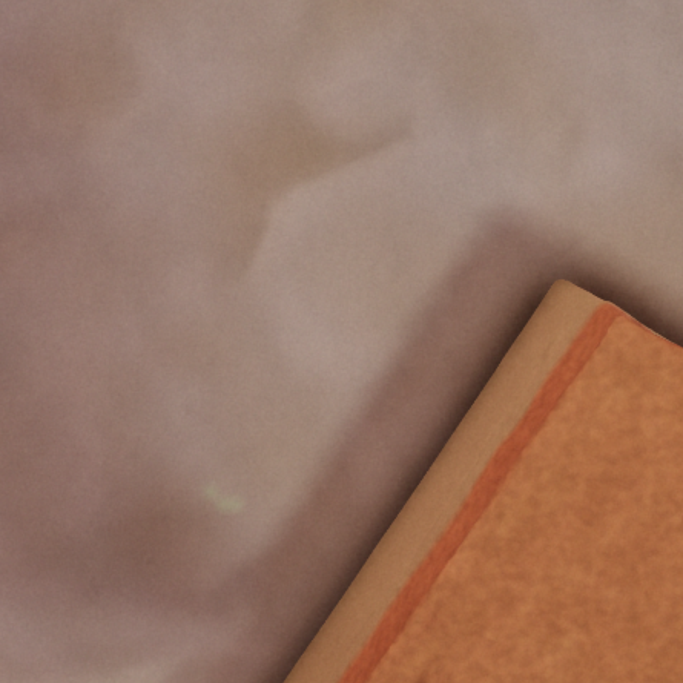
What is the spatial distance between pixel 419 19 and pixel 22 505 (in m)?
0.074

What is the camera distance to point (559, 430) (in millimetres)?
93

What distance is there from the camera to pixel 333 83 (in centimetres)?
10.2

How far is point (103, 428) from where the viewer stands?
109mm

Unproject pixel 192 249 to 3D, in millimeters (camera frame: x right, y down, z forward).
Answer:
(-17, -11, 105)

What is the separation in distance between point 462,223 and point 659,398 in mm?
29

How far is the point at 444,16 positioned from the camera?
3.96 inches

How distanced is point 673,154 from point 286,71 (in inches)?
1.77

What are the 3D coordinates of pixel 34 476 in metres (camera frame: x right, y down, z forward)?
(-0.038, 0.016, 0.110)

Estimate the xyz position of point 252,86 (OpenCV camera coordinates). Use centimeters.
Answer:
(-1.0, -2.9, 10.1)

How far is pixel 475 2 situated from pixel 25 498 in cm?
7.9

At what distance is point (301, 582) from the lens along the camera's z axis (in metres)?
0.114

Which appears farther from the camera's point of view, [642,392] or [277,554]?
[277,554]

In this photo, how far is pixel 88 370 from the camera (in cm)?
10.7

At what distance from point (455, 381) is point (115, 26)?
5.6cm

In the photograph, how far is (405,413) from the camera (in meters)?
0.110

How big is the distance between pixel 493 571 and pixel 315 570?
2.7 cm

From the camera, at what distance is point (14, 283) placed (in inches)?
4.12

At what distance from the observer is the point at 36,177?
0.336ft
